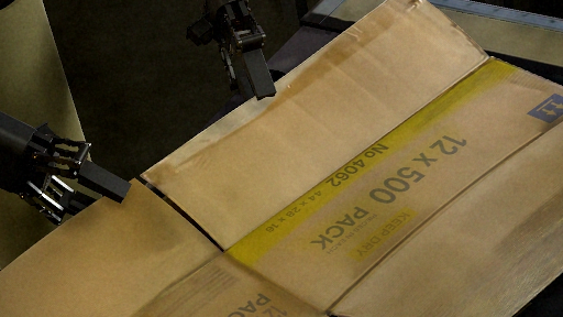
Tell me which of point (558,274) and point (378,8) is more distant from the lens.
Answer:
Point (378,8).
Point (404,6) is how far from point (242,79)?
Answer:
0.23 m.
What distance is there between point (374,120) and point (238,250)?
Answer:
0.25 m.
What is the direct line distance between point (378,8) and point (351,34)?
Answer:
0.06 m.
What is the distance between the camera and point (238,250)?
Answer:
1.88 m.
Compute the depth of point (374,120) in camera coordinates.
Answer:
2.01 m.
